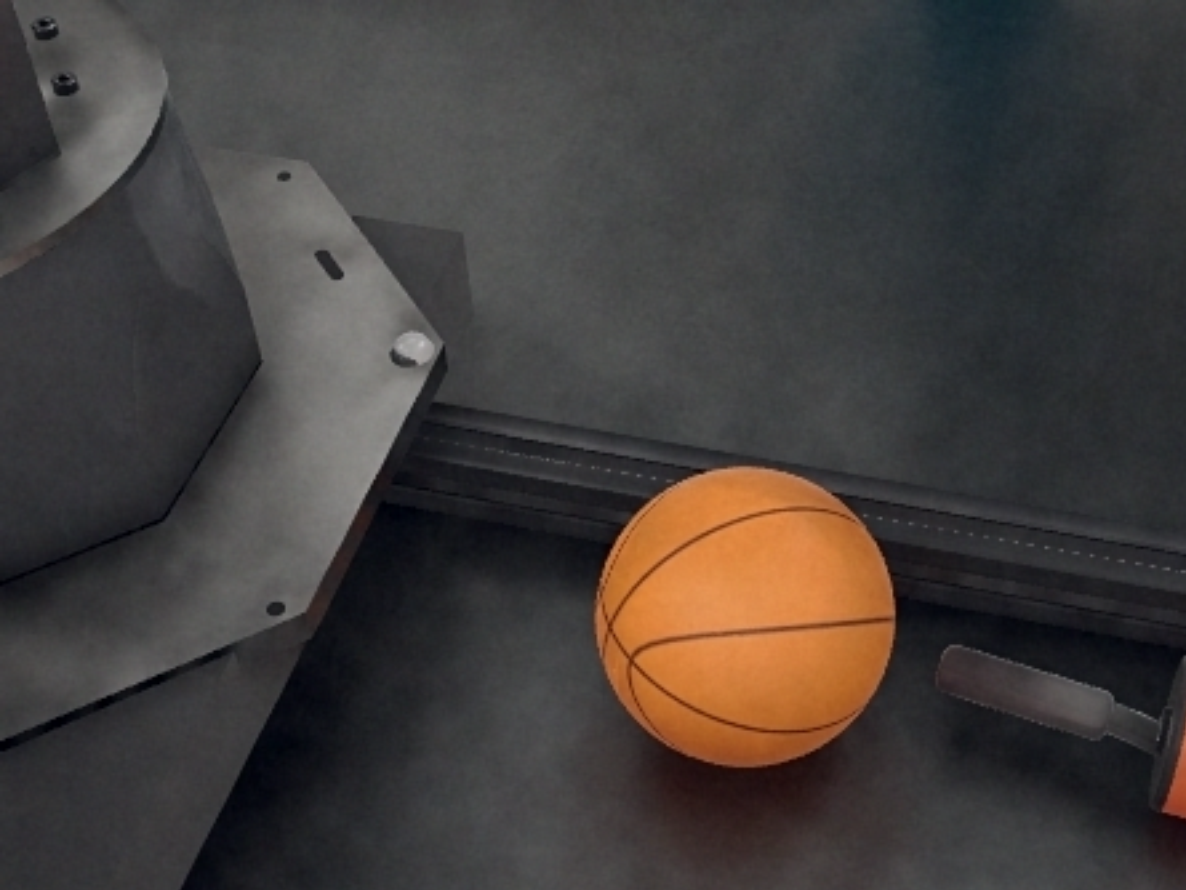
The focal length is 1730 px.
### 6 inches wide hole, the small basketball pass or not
yes

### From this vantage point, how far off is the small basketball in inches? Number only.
13.5

